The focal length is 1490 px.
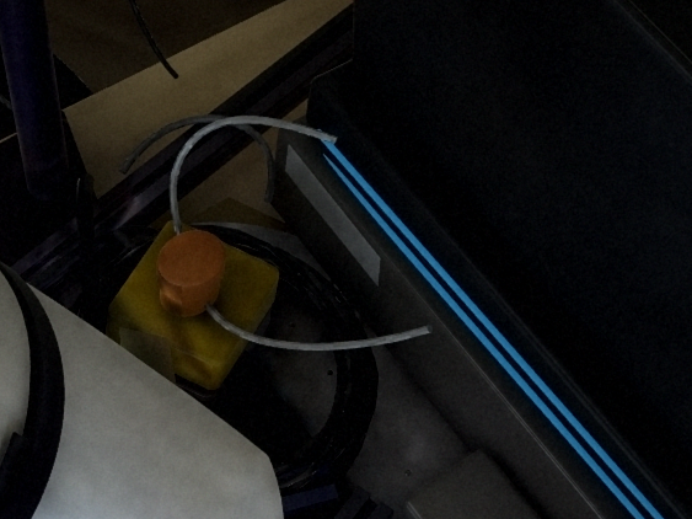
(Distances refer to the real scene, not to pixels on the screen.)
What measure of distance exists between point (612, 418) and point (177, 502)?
40.1 cm

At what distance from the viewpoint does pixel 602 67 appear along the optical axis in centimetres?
63.7

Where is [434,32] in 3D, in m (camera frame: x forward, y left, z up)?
(0.761, -0.045, 0.115)

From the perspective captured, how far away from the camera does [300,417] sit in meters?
0.902

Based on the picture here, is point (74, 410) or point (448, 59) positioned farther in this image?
point (448, 59)

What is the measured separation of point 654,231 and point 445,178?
0.645ft

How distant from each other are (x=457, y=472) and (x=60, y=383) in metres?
0.485

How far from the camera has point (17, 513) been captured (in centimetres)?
38.3

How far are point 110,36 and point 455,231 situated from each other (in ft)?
4.212

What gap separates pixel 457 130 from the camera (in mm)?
801

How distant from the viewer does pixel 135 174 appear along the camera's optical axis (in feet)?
3.125

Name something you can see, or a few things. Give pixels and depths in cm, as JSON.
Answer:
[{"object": "dark gray box", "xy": [476, 509], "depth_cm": 84.5}]

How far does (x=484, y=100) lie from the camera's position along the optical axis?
0.753m

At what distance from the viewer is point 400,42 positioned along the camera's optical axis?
2.636 feet

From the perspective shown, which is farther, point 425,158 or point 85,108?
point 85,108

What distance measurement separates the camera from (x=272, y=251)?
0.925 meters

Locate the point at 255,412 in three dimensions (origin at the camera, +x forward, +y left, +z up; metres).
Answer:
(0.882, 0.054, -0.090)

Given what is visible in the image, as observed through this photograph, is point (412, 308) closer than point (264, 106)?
Yes
